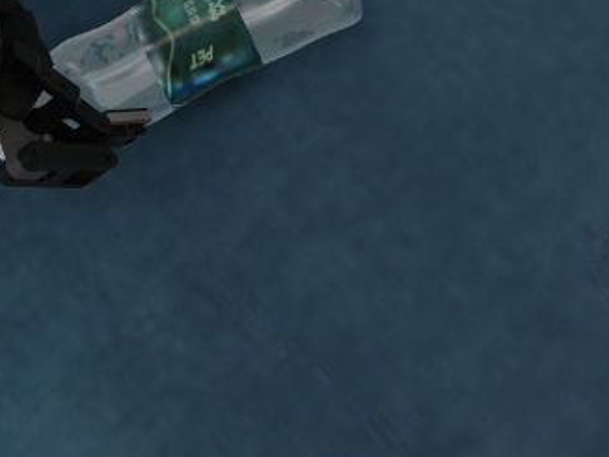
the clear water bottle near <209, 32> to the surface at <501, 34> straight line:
17.5 cm
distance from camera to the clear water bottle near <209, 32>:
63.4 cm
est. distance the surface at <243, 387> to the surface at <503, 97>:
22.5 cm
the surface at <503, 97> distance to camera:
68.2 cm
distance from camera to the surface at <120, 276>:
68.3 cm
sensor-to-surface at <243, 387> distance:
67.2 cm
